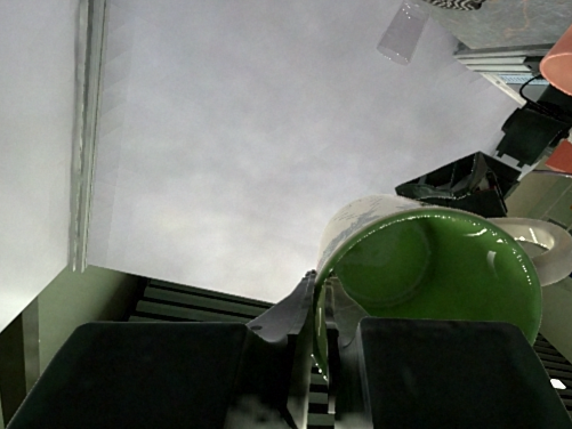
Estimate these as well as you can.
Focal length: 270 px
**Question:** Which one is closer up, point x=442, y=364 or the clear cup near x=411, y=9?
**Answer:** Point x=442, y=364

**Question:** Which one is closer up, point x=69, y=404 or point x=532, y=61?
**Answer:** Point x=69, y=404

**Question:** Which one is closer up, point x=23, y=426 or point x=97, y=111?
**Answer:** Point x=23, y=426

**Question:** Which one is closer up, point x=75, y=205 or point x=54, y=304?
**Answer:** Point x=75, y=205

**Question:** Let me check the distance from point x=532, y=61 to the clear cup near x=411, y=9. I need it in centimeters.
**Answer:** 23.9cm

